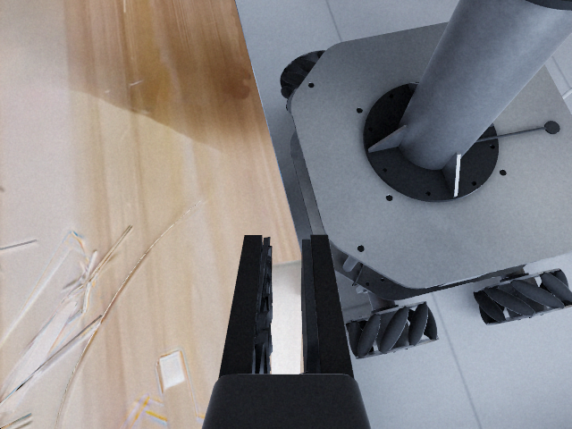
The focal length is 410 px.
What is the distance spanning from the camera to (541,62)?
47.8 centimetres

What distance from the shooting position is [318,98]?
800mm

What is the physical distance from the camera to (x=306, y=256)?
0.456 ft

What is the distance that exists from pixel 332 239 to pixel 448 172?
236 millimetres

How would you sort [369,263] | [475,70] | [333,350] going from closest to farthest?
[333,350]
[475,70]
[369,263]

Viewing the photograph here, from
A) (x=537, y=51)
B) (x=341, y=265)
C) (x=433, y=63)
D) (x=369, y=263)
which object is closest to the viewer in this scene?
(x=537, y=51)

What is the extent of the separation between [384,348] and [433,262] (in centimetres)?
19.9

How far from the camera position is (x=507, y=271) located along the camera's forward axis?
2.780 ft

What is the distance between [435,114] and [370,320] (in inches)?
15.96

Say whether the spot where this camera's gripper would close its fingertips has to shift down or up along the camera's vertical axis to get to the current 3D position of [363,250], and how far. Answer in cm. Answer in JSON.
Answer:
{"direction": "down", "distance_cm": 4.3}

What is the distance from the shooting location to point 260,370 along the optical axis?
0.11m

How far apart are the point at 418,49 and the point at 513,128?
0.806 feet

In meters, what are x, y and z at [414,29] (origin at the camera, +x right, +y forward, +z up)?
(0.270, 0.856, 0.388)

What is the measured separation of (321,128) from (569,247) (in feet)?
1.58

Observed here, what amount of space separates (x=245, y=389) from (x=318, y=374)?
0.040 ft

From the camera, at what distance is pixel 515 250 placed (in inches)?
27.56

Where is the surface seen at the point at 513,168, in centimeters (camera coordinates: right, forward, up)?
(42.0, 75.1, 8.5)

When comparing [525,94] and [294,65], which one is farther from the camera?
[294,65]

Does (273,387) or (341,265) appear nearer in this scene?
(273,387)

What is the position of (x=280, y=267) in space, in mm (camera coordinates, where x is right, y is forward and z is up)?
(-2, 155, -20)

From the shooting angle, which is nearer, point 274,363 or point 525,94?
point 274,363

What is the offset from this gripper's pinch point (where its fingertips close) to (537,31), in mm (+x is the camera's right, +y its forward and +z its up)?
(263, 270, 210)

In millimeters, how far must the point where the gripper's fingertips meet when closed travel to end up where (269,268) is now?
19

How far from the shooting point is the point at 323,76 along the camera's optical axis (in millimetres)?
817

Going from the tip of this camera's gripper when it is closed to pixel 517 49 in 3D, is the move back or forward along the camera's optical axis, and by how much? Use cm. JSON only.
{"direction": "forward", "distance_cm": 29.6}

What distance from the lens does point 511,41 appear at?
1.458ft

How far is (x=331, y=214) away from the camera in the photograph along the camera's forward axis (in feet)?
2.37
